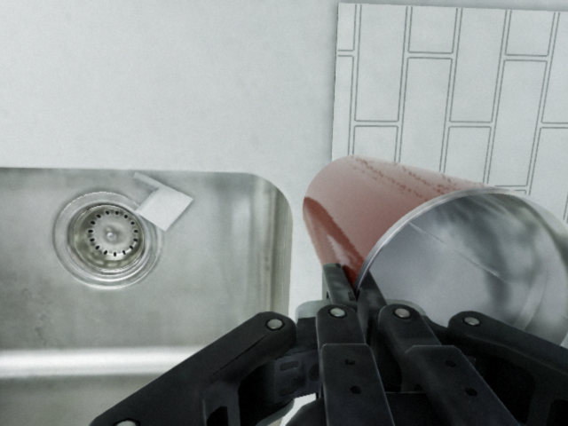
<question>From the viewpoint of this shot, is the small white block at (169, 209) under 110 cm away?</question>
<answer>Yes.</answer>
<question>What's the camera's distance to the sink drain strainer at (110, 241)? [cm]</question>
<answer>51.7 cm.</answer>
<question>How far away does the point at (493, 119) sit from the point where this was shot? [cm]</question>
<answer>33.1 cm.</answer>
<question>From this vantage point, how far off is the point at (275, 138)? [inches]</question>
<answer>12.7 in.</answer>
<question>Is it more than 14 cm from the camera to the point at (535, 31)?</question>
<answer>Yes.</answer>
